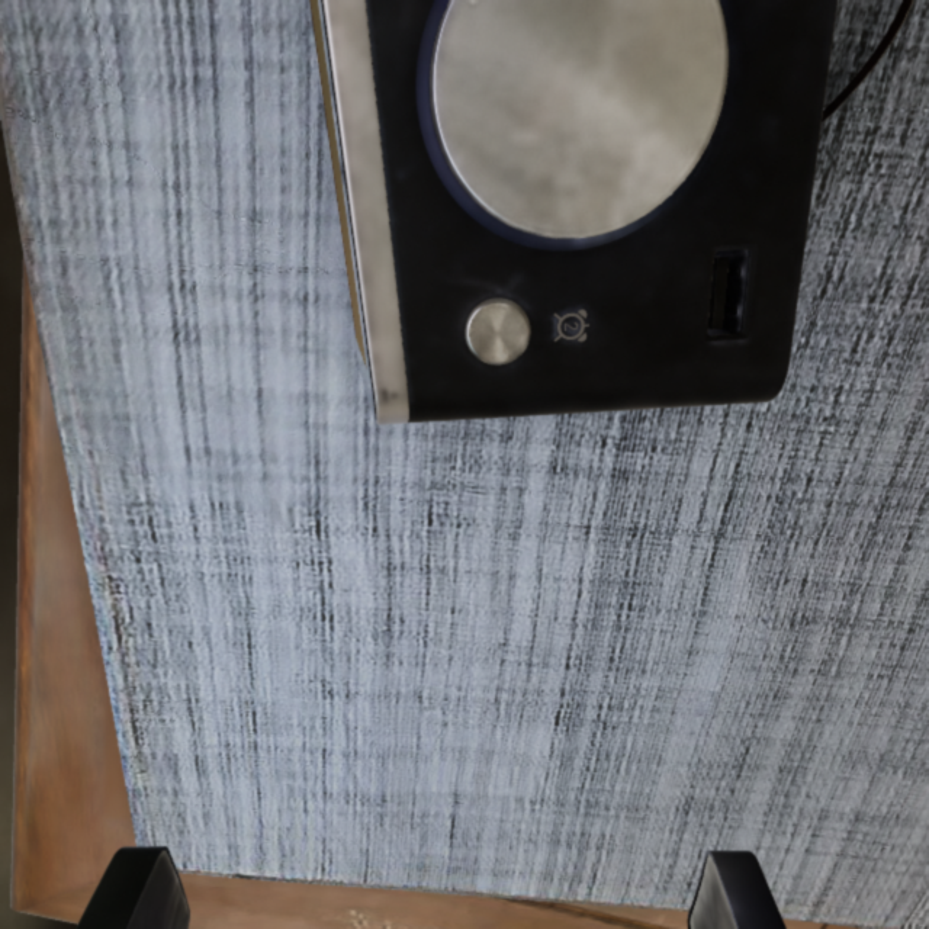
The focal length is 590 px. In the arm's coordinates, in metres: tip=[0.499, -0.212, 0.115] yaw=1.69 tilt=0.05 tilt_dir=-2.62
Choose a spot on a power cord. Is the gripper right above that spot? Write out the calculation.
Power cord: at (836, 106)
Going straight down, the gripper lands at: (456, 569)
Offset right in the image: about 0.085 m
Offset up in the image: about 0.126 m
Image right, in the arm's axes = (cos(yaw), sin(yaw)) = (cos(1.69), sin(1.69)) = (-0.119, 0.993)
Image up, in the arm's axes = (-sin(yaw), cos(yaw)) = (-0.993, -0.119)
Move = offset right * image right + offset up * image up = 0.085 * (-0.119, 0.993) + 0.126 * (-0.993, -0.119) = (-0.135, 0.069) m
Goal = tip + move = (0.499, -0.212) + (-0.135, 0.069) = (0.364, -0.143) m
Length of the move = sqrt((-0.135)^2 + 0.069^2) = 0.152 m
Lined up (within 0.02 m)? 0.152 >= 0.02, so no
